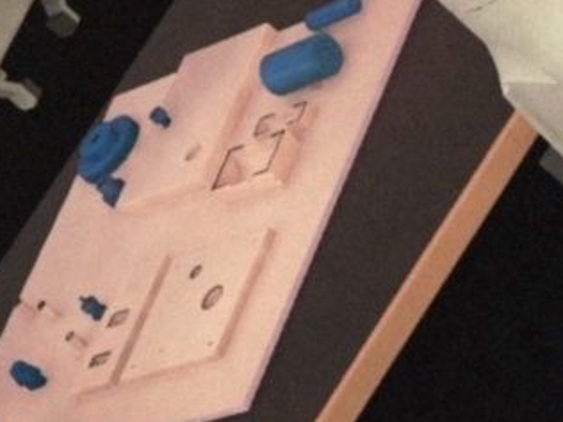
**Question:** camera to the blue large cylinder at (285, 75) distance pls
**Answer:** 2.4 m

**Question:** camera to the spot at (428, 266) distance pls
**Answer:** 2.2 m

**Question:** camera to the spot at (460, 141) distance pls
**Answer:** 2.2 m

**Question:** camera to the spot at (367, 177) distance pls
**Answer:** 2.3 m

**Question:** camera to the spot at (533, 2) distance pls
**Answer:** 2.0 m

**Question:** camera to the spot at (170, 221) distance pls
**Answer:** 2.5 m

